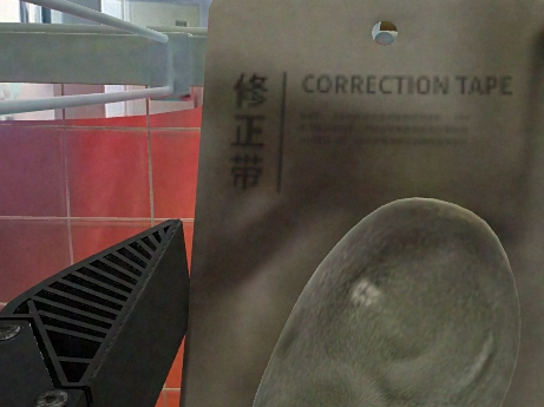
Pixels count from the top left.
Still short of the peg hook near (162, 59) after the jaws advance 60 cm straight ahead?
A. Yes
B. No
B
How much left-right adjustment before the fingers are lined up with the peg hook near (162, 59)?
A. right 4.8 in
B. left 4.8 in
B
